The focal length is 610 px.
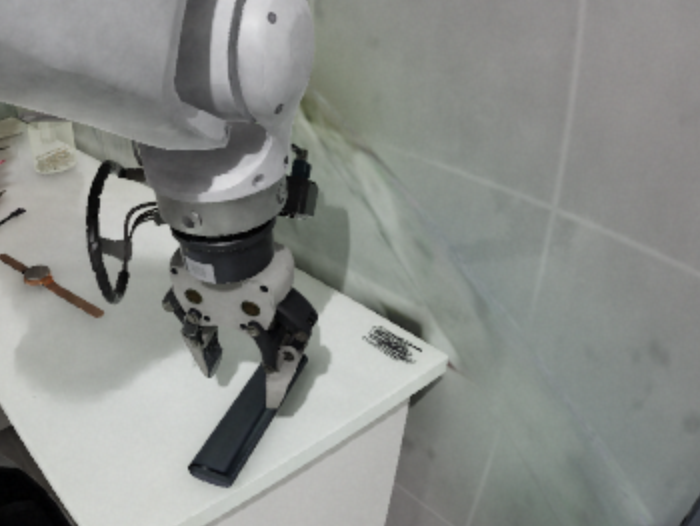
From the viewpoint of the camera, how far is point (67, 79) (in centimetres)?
17.9

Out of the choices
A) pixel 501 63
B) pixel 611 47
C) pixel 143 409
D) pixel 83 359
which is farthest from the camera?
pixel 83 359

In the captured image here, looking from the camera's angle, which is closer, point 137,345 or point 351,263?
point 137,345

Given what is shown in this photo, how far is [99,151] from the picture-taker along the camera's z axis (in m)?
0.961

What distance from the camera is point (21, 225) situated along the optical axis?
2.415 ft

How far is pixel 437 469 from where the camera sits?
0.631m

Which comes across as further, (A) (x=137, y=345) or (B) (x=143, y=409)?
(A) (x=137, y=345)

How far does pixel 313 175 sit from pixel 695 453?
428mm

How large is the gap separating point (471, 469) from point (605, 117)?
374 millimetres

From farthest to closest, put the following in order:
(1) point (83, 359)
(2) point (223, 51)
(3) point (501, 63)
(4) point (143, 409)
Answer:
(1) point (83, 359) → (4) point (143, 409) → (3) point (501, 63) → (2) point (223, 51)

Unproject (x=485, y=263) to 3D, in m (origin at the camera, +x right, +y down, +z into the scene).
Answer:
(0.111, -0.001, 0.495)

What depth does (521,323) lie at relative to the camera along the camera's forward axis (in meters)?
0.489

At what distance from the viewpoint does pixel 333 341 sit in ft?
1.820

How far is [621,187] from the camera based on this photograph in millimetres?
387

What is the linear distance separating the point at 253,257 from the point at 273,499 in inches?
9.17

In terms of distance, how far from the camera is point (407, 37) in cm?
46.4

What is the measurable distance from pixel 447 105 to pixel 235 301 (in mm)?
228

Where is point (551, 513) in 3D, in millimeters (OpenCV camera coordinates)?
(198, 230, 529)

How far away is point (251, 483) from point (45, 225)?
51.5 cm

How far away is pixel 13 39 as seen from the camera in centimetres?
15.4

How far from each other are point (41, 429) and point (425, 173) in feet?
1.233

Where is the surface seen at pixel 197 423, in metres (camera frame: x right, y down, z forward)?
(-0.117, 0.124, 0.450)
